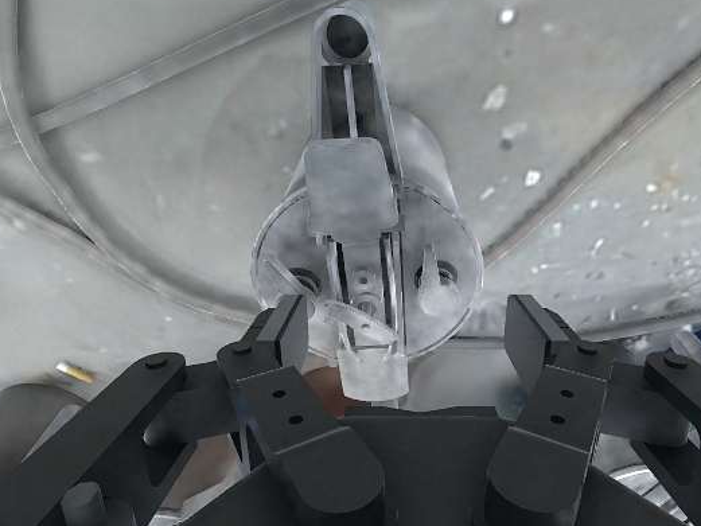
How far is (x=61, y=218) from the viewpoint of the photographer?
1.209ft

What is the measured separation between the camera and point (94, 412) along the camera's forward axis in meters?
0.090

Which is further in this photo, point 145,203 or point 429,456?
point 145,203

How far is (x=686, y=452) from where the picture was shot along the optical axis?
96 millimetres

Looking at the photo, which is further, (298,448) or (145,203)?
(145,203)

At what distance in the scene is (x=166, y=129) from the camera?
1.057ft

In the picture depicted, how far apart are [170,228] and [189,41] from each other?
14.3 centimetres

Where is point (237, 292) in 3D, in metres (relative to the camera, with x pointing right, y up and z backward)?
(-0.099, -0.027, -0.399)

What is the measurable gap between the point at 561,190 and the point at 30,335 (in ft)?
1.615

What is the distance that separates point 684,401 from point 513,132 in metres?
0.254

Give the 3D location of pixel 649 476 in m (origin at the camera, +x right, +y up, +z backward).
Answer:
(0.217, -0.155, -0.298)

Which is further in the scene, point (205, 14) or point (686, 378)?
point (205, 14)

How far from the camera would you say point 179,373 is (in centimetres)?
10.5

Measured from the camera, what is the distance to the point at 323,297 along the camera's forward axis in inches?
8.82

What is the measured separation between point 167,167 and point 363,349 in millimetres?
217

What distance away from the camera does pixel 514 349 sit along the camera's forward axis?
0.140 m

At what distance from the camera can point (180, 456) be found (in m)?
0.106
